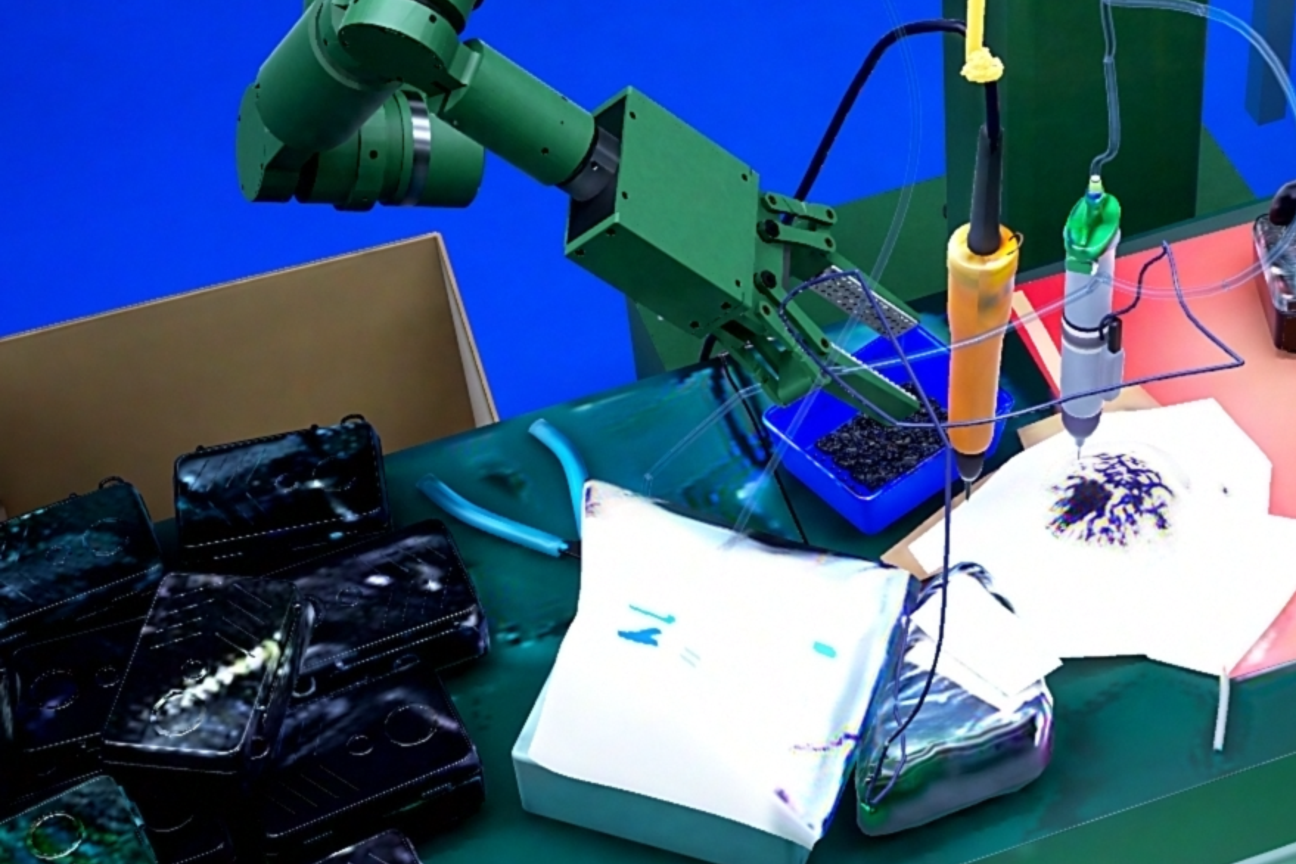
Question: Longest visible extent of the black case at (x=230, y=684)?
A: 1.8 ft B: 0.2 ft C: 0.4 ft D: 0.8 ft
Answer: C

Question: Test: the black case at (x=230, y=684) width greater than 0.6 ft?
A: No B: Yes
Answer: A

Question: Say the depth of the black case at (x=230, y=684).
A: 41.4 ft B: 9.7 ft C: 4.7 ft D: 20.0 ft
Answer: C

